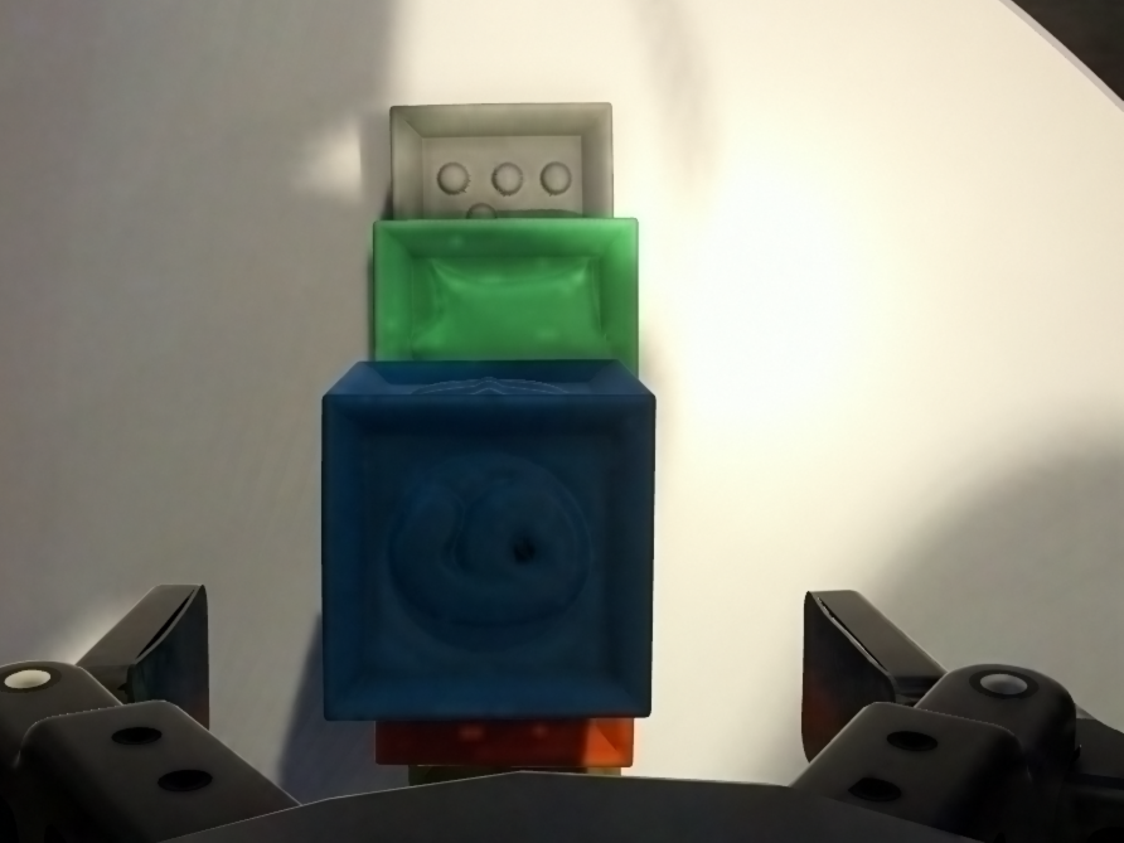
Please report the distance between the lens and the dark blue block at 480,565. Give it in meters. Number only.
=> 0.210
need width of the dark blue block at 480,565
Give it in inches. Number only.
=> 2.1
